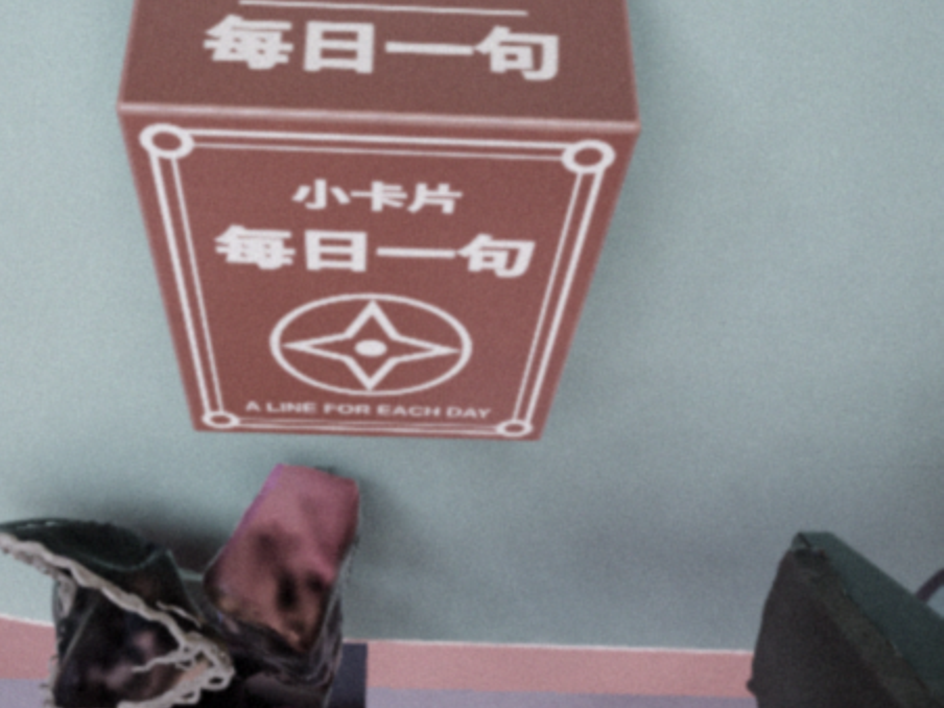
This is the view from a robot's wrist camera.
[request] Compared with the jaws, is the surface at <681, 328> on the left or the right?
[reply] Right.
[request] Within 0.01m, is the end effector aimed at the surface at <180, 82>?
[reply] No.
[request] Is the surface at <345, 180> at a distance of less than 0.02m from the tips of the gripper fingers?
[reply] No.
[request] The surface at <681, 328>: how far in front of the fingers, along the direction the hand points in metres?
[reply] 0.066m.
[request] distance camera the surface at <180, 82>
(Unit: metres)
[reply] 0.092m.
